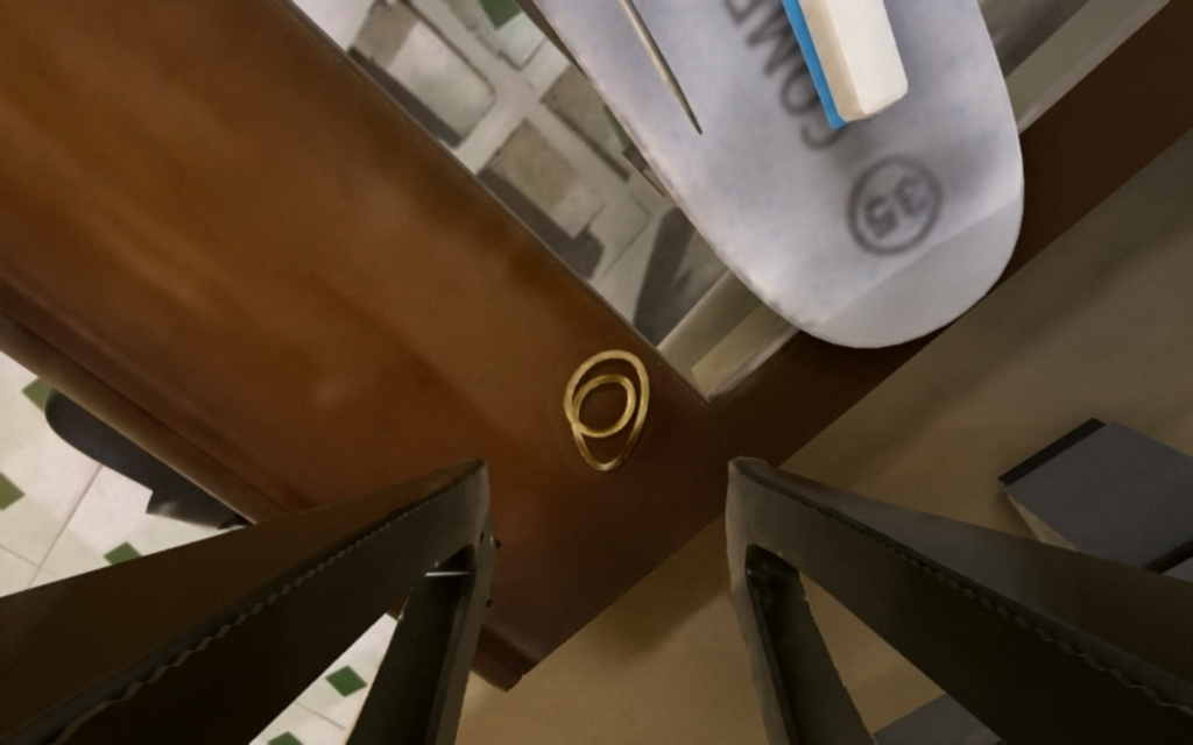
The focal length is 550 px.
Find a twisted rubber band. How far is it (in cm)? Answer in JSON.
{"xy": [571, 413], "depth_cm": 11.8}
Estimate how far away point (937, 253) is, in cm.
10.0
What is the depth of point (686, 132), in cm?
9.6
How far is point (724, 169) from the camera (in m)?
0.098
